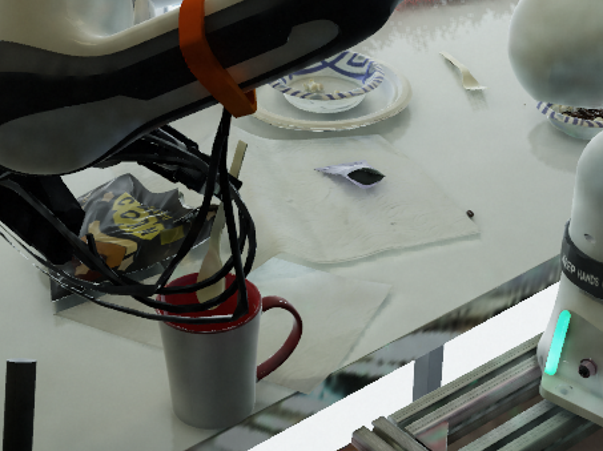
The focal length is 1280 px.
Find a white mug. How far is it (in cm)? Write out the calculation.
Pixel: (224, 391)
Edge pixels: (169, 385), (301, 321)
Span in the image = √((301 - 169)² + (385 - 321)²) = 147 px
Physical span ≈ 12.6 cm
Distance from the camera = focal length × physical span / span in the image = 1280 × 12.6 / 147 = 109.7 cm
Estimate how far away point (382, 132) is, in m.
1.574
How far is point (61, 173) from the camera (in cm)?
73.8
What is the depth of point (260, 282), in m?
1.289
